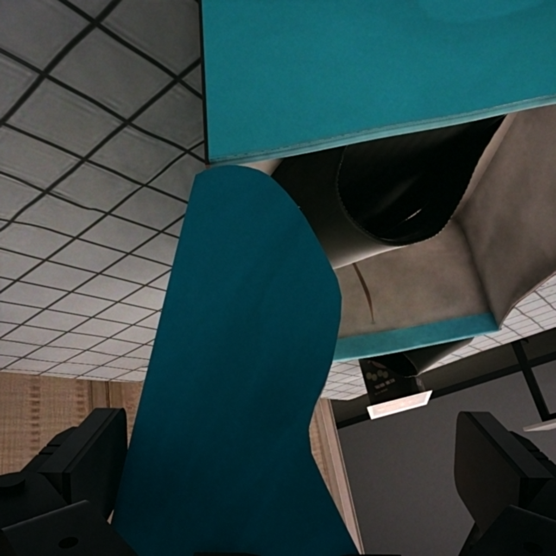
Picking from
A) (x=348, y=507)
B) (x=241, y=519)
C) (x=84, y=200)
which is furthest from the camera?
(x=348, y=507)

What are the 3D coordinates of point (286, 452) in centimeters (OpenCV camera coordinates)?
(0.2, 3.8, 11.9)

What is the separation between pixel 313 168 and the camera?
30.3 centimetres

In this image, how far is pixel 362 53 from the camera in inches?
7.08

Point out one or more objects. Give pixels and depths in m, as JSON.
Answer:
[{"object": "white-edged picture card", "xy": [398, 405], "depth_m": 0.804}]

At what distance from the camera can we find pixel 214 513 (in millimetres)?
117

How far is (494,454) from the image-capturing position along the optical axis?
115 mm

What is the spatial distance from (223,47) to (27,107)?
0.424ft

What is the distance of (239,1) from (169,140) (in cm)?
12.7

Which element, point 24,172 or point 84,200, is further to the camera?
point 84,200

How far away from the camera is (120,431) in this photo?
135mm

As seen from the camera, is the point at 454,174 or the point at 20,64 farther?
the point at 454,174

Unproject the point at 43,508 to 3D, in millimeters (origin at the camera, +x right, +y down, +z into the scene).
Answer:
(-39, 38, 89)

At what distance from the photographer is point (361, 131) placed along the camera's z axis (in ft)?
0.552

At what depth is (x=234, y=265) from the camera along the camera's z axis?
140mm

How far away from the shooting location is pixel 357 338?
42.2 centimetres

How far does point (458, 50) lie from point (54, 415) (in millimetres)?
728

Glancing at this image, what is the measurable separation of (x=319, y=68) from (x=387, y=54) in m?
0.023
